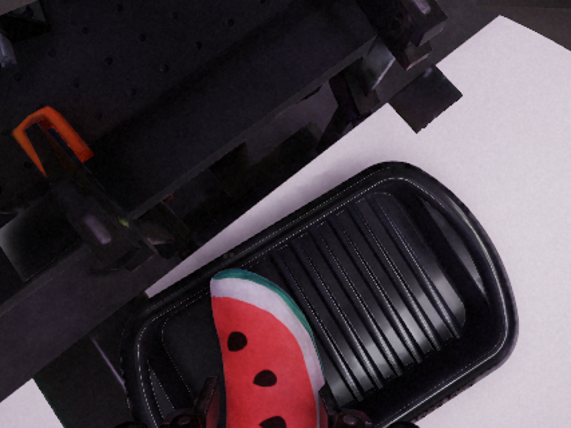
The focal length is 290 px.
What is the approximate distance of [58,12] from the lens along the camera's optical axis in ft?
0.574

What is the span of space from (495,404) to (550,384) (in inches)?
1.69

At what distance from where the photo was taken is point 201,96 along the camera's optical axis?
19.0cm

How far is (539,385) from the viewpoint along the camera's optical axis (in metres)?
0.227

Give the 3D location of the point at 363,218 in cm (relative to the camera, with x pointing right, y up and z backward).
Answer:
(5.8, -0.4, -22.6)

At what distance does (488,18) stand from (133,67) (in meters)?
1.394

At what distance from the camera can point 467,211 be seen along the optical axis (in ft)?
0.671

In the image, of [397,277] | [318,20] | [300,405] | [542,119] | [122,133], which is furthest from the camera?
[542,119]

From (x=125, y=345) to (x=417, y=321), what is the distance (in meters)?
0.203

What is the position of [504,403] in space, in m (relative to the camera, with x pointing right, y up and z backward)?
(0.157, -0.137, -0.224)

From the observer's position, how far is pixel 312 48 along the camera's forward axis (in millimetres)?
199

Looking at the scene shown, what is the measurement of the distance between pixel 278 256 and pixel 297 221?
0.127 ft

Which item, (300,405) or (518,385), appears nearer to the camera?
(300,405)

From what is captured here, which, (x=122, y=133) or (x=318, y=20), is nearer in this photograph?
(x=122, y=133)

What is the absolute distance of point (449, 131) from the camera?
9.48 inches

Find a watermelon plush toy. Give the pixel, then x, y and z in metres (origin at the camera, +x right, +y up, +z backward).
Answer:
(286, 364), at (0.000, -0.072, -0.141)

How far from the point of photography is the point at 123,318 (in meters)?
0.208

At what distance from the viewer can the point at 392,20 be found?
16.5cm
